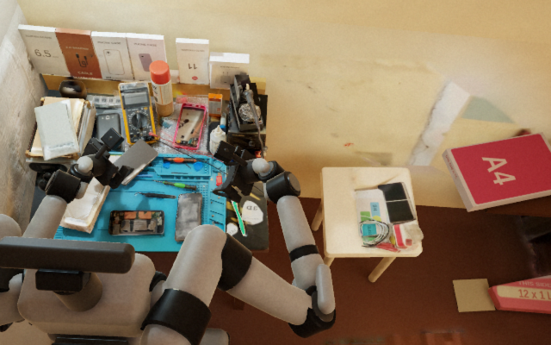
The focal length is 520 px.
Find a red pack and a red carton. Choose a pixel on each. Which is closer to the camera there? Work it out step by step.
Red pack: at (508, 178), depth ≈ 172.8 cm
Red carton: at (530, 297), depth ≈ 220.2 cm
Depths: 172.8 < 220.2
Closer: red pack
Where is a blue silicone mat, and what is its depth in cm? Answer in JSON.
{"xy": [121, 203], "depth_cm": 147.5}
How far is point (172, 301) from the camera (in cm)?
81.0
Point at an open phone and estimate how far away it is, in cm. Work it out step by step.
Location: (129, 227)
Edge pixels: (109, 222), (164, 222)
Span in the image = 164 - 109 = 55 px
Real span ≈ 14.9 cm
Distance = focal length · real span / span in the image = 520 · 14.9 / 55 = 140.9 cm
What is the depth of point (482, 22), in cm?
143.5
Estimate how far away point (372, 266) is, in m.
2.25
